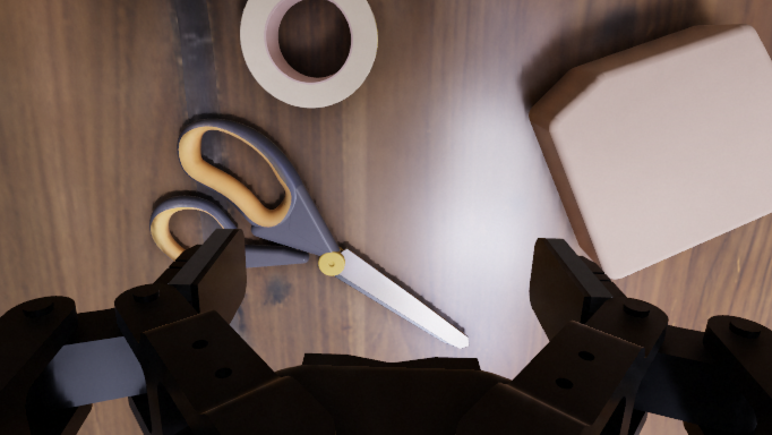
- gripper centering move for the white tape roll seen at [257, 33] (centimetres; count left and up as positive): 6.0, 6.5
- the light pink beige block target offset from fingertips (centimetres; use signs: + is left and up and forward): -13.8, 2.9, 8.7
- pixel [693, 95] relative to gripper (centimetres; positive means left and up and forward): -13.7, 3.8, 8.8
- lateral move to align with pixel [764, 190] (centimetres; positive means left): -17.9
